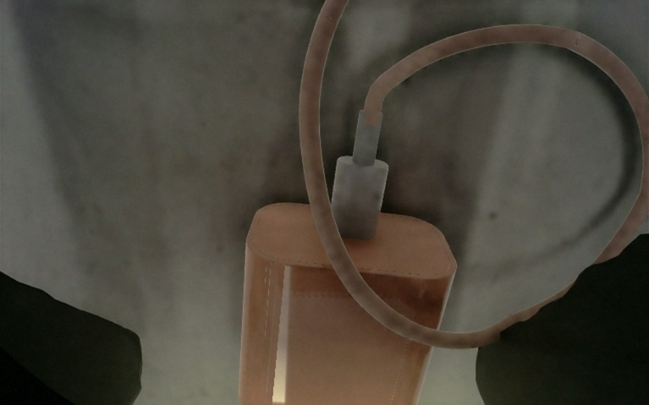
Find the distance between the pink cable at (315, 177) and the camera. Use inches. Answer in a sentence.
In this image, the depth of the pink cable at (315, 177) is roughly 2.7 inches.
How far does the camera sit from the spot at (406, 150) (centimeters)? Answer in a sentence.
The spot at (406, 150) sits 9.9 centimeters from the camera.
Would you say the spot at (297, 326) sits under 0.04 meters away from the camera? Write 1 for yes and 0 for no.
0
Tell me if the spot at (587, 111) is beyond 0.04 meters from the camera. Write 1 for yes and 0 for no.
1
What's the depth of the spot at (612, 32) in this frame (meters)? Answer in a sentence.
The estimated depth of the spot at (612, 32) from the camera is 0.089 meters.
